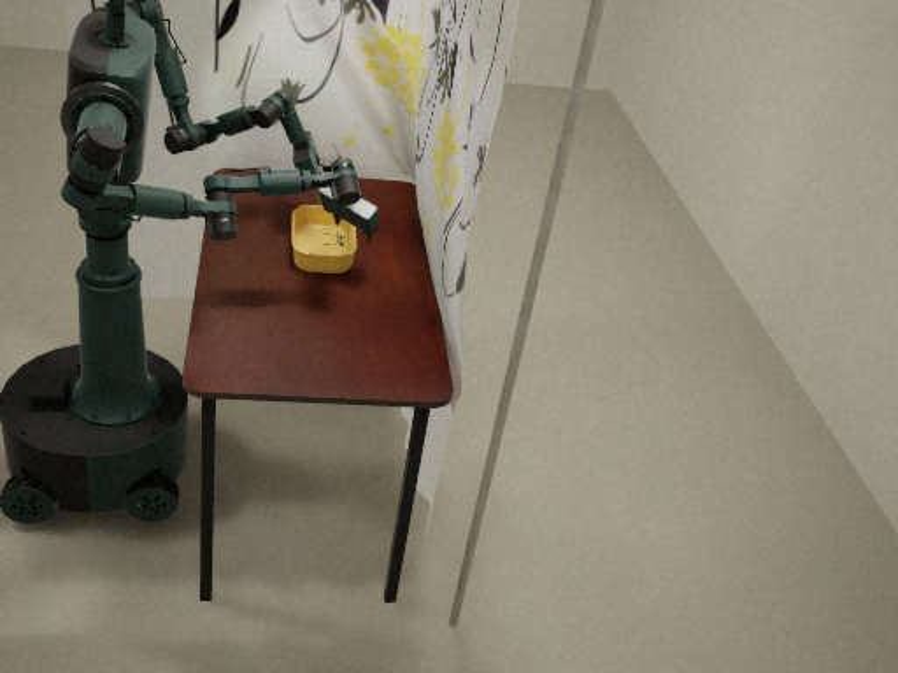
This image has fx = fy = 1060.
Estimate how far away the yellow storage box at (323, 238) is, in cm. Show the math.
Physical size ~ 17.1 cm
Edge pixels: (293, 237), (355, 241)
Size in pixels = sqrt((355 - 293)**2 + (241 - 237)**2) = 62 px
Depth = focal length * physical size / size in pixels = 1060 * 17.1 / 62 = 292.4 cm
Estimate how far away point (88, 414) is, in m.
2.817
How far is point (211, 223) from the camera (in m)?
2.300
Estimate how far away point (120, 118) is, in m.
2.174
